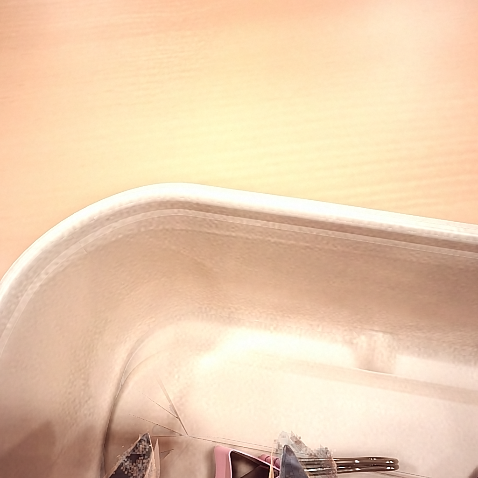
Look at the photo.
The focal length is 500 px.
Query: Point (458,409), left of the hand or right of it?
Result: Right
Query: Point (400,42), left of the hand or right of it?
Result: Right
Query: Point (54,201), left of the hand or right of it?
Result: Left
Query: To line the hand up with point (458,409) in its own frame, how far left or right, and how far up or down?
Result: Right 6.9 cm, down 1.8 cm
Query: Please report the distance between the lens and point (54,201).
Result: 17.8 cm
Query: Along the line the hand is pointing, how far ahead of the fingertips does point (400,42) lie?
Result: 13.3 cm
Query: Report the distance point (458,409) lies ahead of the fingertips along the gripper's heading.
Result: 3.7 cm
